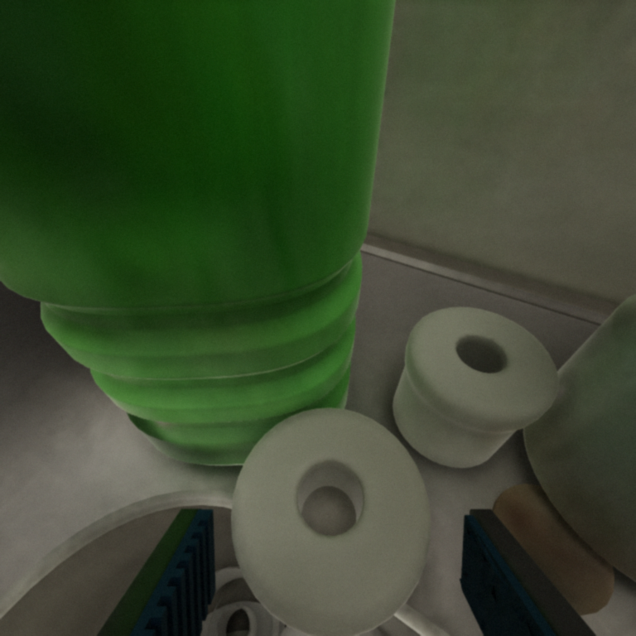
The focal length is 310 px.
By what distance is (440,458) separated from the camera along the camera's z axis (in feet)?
0.464

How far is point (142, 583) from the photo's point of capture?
6.3 cm

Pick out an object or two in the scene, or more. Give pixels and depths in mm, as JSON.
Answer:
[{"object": "white hollow cylinder", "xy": [360, 575], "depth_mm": 76}]

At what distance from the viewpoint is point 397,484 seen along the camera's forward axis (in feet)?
0.295

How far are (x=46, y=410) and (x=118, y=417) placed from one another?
40 mm

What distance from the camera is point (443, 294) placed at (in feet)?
0.756

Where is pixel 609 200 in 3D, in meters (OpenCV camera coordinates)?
(0.176, -0.071, 0.186)

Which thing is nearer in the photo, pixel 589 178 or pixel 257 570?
pixel 257 570

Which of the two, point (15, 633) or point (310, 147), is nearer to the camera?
point (310, 147)

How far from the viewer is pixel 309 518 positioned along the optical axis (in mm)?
130

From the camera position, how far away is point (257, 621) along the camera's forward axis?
0.670 ft

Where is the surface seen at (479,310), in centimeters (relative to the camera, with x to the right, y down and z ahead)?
(7.4, -0.4, 14.2)

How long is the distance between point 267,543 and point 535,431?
0.397 ft

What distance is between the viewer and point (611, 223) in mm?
193

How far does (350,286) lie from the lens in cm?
9.3

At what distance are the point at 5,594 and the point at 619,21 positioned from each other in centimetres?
35.3

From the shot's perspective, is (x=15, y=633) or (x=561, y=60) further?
(x=561, y=60)

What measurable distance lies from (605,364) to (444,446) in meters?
0.065
